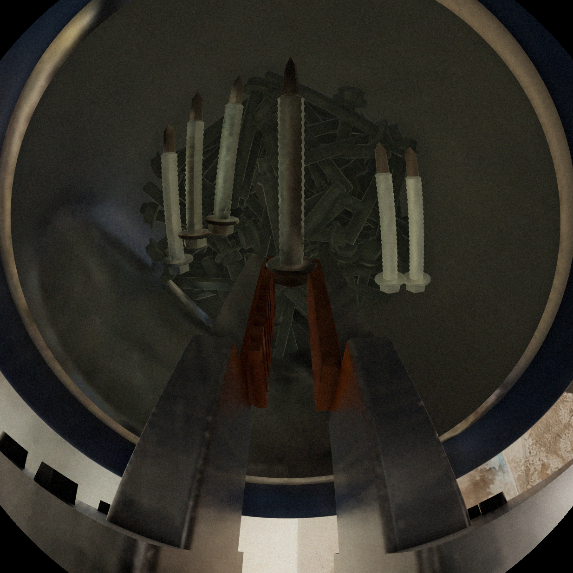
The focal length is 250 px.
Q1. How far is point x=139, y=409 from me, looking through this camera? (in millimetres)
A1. 69 mm

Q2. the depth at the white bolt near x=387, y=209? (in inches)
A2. 3.1 in

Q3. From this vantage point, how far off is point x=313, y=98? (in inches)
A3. 2.7 in

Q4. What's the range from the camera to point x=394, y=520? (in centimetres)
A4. 1.2 cm

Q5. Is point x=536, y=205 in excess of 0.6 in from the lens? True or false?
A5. True

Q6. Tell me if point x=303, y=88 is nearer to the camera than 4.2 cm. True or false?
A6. False

